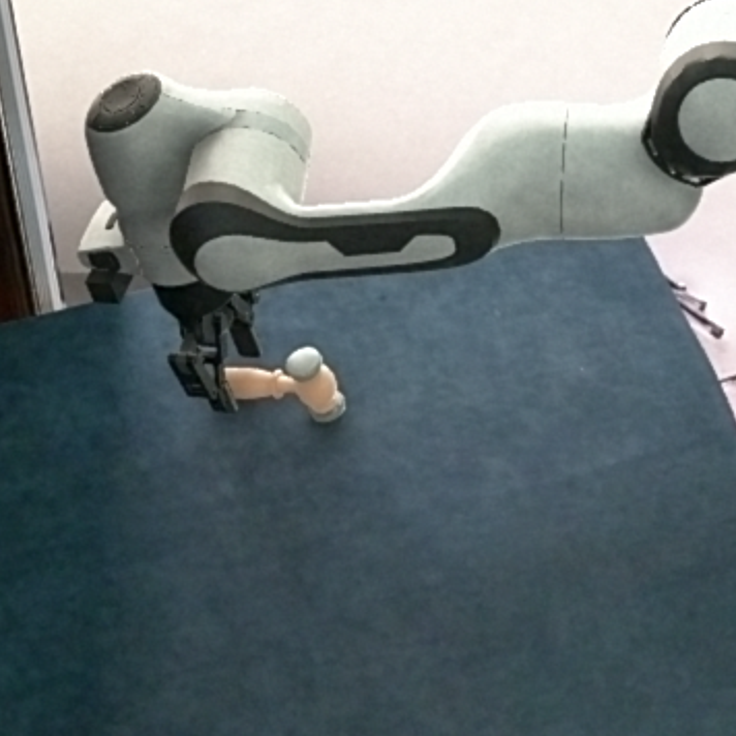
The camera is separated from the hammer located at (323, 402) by 2.61 m.
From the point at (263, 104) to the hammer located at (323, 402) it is 0.32 m.
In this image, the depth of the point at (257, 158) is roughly 2.37 m.
